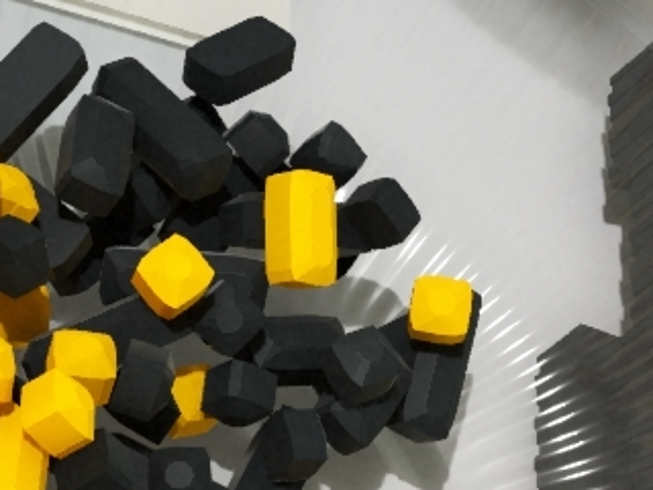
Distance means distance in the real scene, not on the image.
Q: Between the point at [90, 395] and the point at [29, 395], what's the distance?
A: Roughly 1.2 centimeters
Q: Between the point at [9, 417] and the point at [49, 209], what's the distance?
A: Roughly 3.4 centimeters
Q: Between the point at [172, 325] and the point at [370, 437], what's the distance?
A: Roughly 3.2 centimeters
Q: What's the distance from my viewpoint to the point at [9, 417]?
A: Roughly 31.3 centimeters
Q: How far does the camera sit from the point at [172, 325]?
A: Roughly 33.0 centimeters
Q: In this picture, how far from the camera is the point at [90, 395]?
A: Roughly 32.1 centimeters
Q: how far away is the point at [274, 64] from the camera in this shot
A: Roughly 35.1 centimeters
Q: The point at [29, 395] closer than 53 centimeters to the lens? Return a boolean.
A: True
